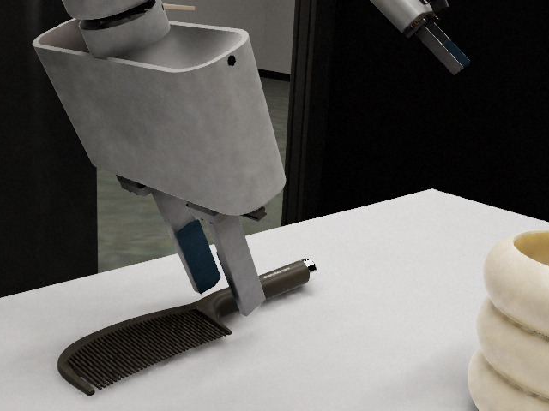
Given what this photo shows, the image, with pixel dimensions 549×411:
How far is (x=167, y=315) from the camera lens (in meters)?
0.479

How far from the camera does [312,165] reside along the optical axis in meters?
2.011

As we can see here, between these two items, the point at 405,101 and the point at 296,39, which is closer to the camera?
the point at 405,101

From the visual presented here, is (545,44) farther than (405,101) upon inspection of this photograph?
No

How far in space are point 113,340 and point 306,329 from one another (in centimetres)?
13.0

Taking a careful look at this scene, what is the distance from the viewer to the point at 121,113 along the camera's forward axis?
0.403 m

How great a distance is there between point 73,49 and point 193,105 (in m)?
0.102

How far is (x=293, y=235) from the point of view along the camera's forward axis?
0.679 metres

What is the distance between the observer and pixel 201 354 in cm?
45.2

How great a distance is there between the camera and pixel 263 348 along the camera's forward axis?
18.32 inches

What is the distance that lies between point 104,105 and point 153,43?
0.053m

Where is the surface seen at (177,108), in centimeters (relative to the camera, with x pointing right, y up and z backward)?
(-4.8, 4.8, -35.8)

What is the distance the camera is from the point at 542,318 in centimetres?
34.6

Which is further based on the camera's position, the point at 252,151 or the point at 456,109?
the point at 456,109

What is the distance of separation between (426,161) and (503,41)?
339mm

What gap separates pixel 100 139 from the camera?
0.444 meters

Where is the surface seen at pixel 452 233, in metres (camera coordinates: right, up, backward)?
(0.177, -0.028, -0.714)
